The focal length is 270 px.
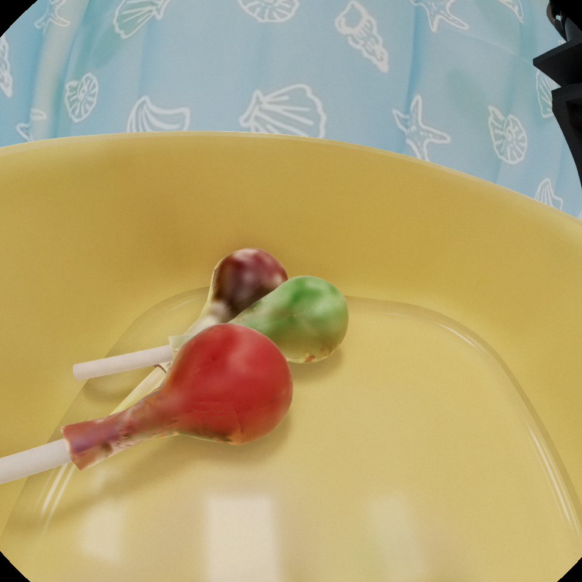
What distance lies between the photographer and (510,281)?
8.1 centimetres

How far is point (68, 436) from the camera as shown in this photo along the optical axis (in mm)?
29

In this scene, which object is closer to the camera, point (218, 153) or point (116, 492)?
point (116, 492)

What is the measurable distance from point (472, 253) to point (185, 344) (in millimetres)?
109

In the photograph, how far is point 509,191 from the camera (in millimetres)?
78

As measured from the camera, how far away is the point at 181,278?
0.098 m

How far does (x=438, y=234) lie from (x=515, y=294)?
4.1cm

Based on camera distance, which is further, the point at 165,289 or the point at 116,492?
the point at 165,289

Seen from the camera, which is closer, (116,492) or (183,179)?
(116,492)

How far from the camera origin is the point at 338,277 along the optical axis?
108 mm

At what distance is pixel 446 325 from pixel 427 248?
0.035 meters

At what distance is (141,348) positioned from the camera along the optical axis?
0.250ft

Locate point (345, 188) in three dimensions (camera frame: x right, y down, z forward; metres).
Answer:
(0.021, -0.039, 0.096)

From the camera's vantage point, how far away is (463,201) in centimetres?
9.1

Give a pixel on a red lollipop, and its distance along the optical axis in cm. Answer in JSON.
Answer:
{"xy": [248, 386], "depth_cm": 4.5}

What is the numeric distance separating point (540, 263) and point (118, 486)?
0.143 m

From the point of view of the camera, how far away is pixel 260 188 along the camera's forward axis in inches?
3.83

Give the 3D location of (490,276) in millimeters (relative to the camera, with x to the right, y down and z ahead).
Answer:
(82, -6, 89)
